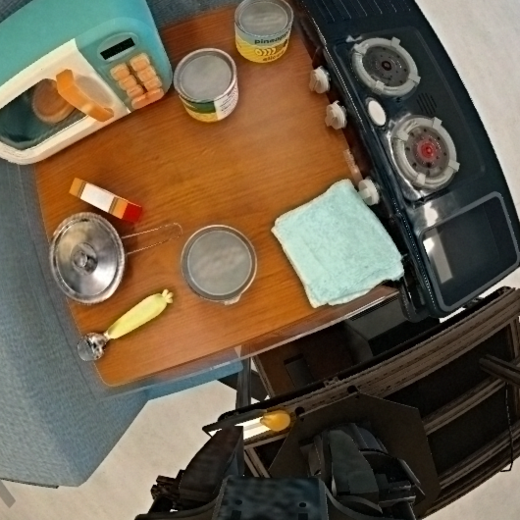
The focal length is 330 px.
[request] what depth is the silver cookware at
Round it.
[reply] 12 inches
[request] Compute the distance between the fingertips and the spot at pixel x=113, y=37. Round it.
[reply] 12 inches
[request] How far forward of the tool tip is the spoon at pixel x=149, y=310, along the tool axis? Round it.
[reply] 7 inches
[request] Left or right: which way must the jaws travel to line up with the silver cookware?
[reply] Left
